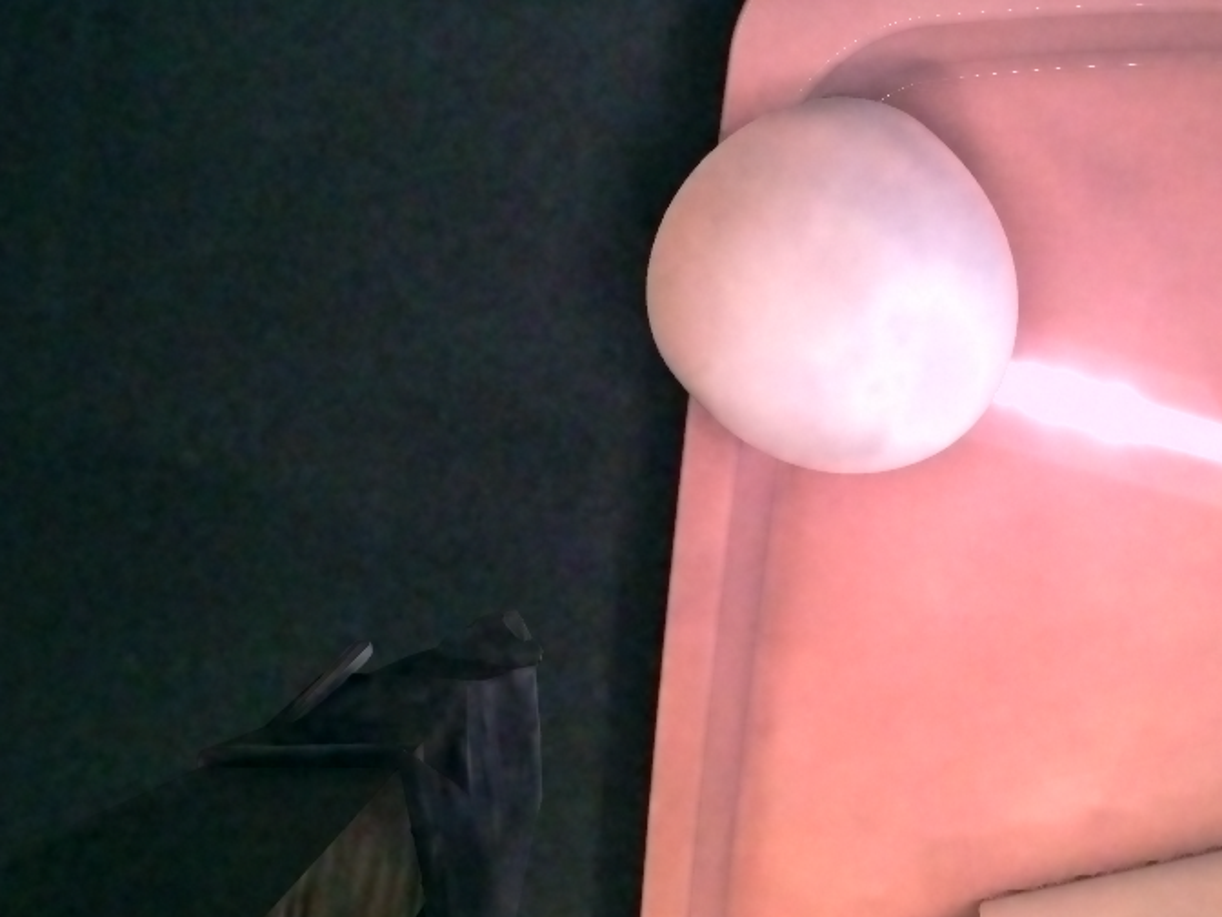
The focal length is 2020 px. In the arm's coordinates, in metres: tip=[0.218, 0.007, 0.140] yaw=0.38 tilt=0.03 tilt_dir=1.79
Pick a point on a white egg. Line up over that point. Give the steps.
White egg: pixel (775, 312)
Where the gripper would land: (883, 312)
Offset right in the picture: about -0.010 m
Offset up in the picture: about 0.000 m
Picture right, in the arm's axes = (cos(yaw), sin(yaw)) = (cos(0.38), sin(0.38)) = (0.929, 0.371)
Picture up, in the arm's axes = (-sin(yaw), cos(yaw)) = (-0.371, 0.929)
Move = offset right * picture right + offset up * picture up = -0.010 * (0.929, 0.371) + 0.000 * (-0.371, 0.929) = (-0.009, -0.004) m
New position = tip + move = (0.218, 0.007) + (-0.009, -0.004) = (0.209, 0.003) m
Distance to move = sqrt((-0.009)^2 + (-0.004)^2) = 0.010 m
Already lined up (within 0.02 m)? 0.010 < 0.02, so yes
